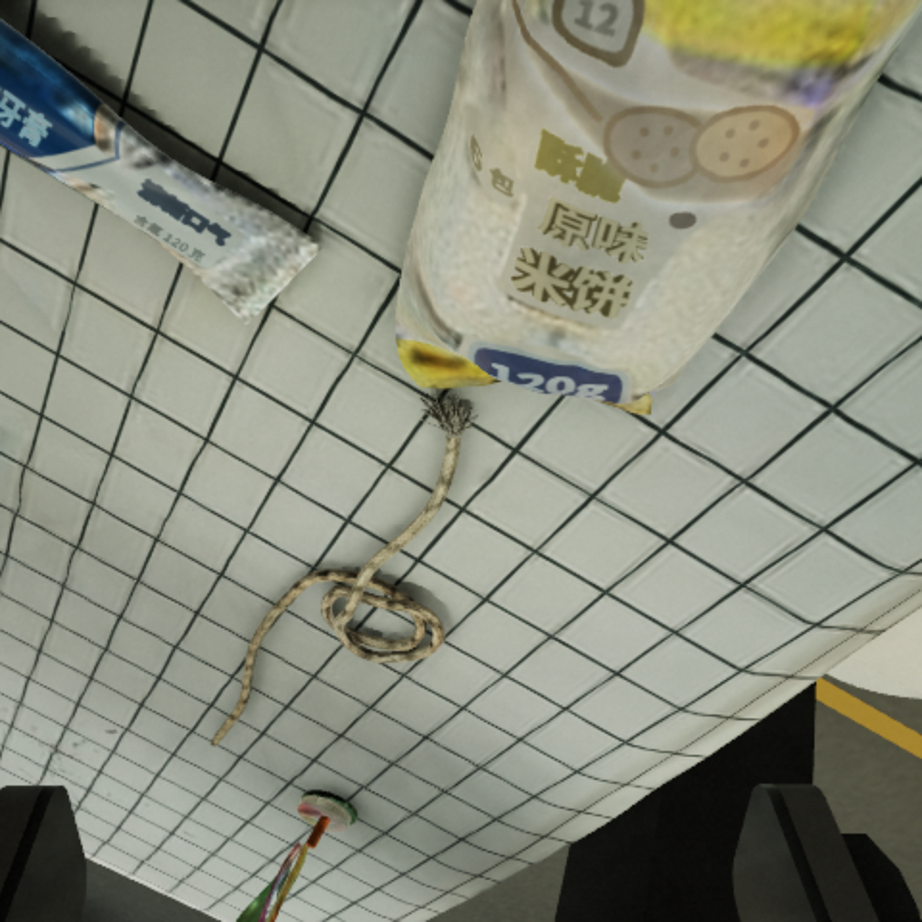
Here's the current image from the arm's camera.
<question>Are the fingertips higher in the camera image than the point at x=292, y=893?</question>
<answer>Yes.</answer>
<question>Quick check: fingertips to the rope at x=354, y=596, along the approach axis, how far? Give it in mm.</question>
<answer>291 mm.</answer>
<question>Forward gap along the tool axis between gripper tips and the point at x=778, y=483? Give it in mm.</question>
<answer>233 mm.</answer>
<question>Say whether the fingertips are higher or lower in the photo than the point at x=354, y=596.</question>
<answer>Lower.</answer>
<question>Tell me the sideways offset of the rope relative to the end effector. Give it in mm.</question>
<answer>26 mm to the left.</answer>
